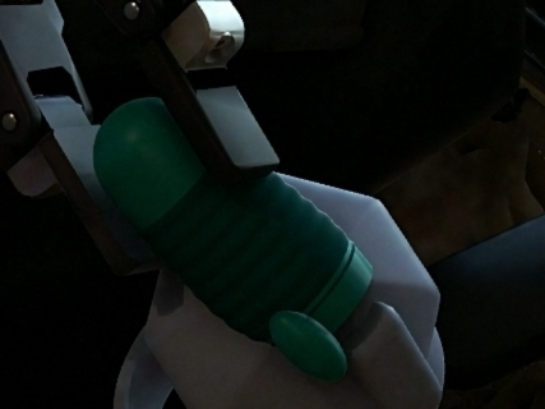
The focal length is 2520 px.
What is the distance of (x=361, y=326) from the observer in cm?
58.3

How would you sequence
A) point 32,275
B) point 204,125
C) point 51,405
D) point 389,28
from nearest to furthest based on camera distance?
point 204,125 < point 389,28 < point 32,275 < point 51,405

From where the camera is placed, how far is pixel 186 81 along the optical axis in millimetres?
565

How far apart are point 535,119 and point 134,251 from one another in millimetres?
823

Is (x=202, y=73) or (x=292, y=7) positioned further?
(x=292, y=7)

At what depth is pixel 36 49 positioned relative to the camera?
1.955 feet

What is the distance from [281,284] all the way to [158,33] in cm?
6.3

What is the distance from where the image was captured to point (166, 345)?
587mm

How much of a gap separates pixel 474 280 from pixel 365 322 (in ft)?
0.923

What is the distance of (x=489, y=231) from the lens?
4.005 ft

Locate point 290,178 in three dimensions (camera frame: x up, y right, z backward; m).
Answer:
(0.006, 0.004, -0.608)

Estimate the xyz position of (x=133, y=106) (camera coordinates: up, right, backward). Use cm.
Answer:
(2.2, -3.2, -57.1)

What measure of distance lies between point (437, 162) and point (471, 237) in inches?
1.54

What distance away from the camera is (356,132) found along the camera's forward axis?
875 millimetres

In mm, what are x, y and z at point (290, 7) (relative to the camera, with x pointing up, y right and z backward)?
(69, 6, -880)

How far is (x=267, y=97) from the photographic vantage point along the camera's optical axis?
35.15 inches

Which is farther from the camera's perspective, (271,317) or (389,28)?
(389,28)

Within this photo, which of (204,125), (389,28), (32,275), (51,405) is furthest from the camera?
(51,405)

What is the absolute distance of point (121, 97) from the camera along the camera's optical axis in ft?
3.072

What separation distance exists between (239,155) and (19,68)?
0.061 metres

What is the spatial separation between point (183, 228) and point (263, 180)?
22 millimetres

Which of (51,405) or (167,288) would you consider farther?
(51,405)

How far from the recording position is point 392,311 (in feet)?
1.921
